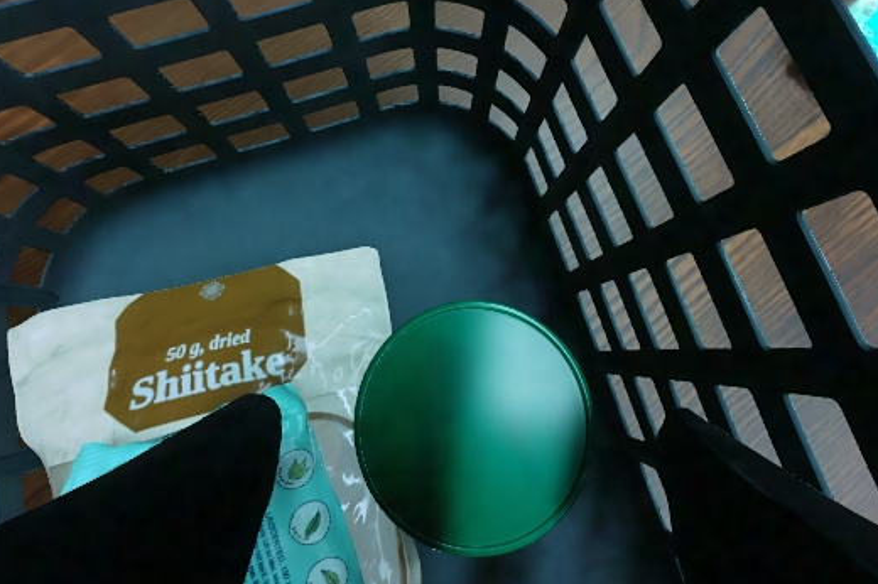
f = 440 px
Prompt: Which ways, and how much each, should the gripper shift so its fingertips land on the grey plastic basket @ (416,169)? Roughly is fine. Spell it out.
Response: Two centimetres to the left, two centimetres up and fifteen centimetres forward.

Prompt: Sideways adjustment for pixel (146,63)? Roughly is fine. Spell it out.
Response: Eleven centimetres to the left.

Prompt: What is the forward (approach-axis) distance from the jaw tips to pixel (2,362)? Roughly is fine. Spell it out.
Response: Six centimetres.

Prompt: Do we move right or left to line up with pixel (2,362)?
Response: Left.

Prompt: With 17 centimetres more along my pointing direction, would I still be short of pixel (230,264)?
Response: No.

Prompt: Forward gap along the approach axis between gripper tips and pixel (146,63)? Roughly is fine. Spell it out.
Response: Nine centimetres.

